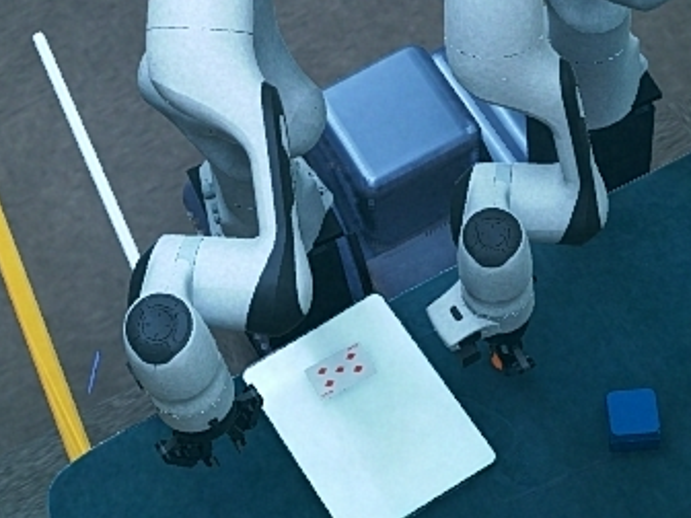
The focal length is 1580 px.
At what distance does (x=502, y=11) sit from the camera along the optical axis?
169.4 cm

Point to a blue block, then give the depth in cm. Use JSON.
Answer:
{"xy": [622, 418], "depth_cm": 202.5}

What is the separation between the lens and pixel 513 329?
196.8cm

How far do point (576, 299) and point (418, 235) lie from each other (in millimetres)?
334

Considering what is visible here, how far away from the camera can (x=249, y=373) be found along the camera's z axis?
217.9 cm

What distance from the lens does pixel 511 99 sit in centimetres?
177.7

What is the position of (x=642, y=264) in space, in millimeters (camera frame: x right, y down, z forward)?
(406, 7, 2189)

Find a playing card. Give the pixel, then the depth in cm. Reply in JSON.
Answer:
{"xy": [352, 358], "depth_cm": 216.4}

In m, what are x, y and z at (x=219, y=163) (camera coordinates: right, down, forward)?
(-0.165, -0.125, 2.061)

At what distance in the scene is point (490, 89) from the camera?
5.791 feet

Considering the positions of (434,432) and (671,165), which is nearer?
(434,432)

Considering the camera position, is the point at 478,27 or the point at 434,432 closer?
the point at 478,27

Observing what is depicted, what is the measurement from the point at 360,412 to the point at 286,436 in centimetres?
10.5

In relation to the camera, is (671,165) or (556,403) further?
(671,165)

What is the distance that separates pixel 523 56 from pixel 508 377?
0.55 m

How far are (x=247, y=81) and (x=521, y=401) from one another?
0.72 metres

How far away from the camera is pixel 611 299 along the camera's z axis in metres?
2.17

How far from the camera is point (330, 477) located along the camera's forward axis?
2092 mm

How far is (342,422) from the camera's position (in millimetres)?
2127

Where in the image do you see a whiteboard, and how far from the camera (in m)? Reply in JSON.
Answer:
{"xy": [404, 418], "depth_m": 2.119}
